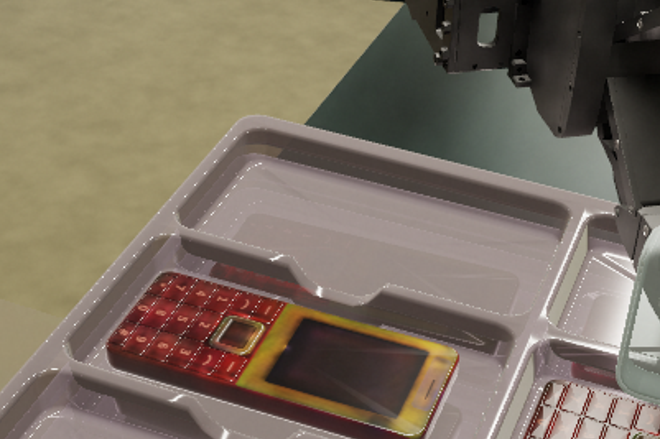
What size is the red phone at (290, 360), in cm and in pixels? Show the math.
Physical span ≈ 13.3 cm
Edge pixels: (128, 313), (442, 405)
Span in the image = sqrt((442 - 128)^2 + (405 - 313)^2) = 327 px
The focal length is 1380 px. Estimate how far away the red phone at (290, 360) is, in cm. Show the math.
Depth = focal length * physical span / span in the image = 1380 * 13.3 / 327 = 56.1 cm
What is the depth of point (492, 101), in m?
0.86
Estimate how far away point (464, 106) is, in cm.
85.3
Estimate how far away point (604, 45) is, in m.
0.53
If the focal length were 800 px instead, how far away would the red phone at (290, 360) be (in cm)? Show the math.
Depth = focal length * physical span / span in the image = 800 * 13.3 / 327 = 32.5 cm
